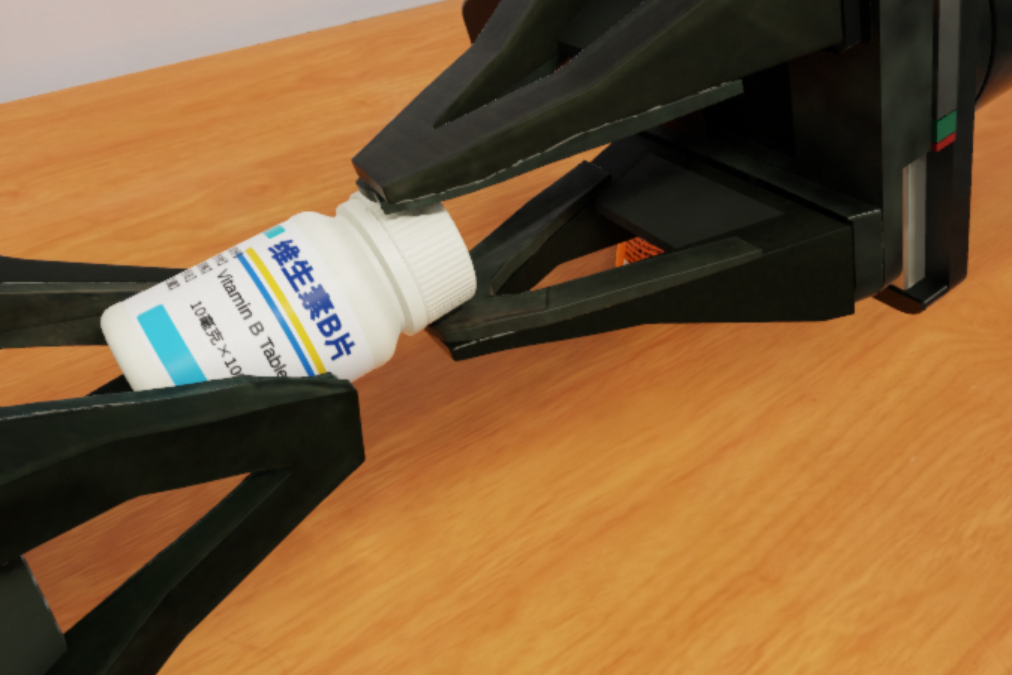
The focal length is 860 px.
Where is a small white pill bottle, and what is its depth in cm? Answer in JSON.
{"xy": [320, 270], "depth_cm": 12.3}
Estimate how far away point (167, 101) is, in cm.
54.3
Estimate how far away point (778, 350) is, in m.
0.396
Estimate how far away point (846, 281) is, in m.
0.155
